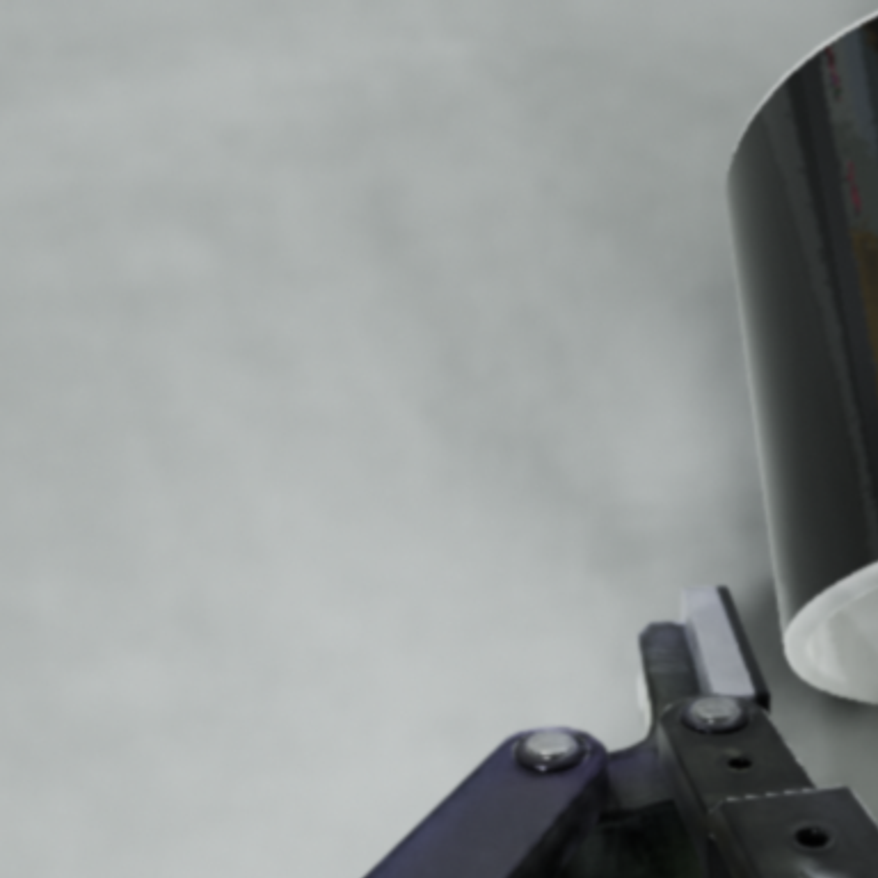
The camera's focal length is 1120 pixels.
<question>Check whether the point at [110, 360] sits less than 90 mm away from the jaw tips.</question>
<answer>No</answer>
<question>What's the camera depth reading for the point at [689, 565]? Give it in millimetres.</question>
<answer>Estimated at 208 mm.</answer>
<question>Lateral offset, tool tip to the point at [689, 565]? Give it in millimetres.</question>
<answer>12 mm to the left.</answer>
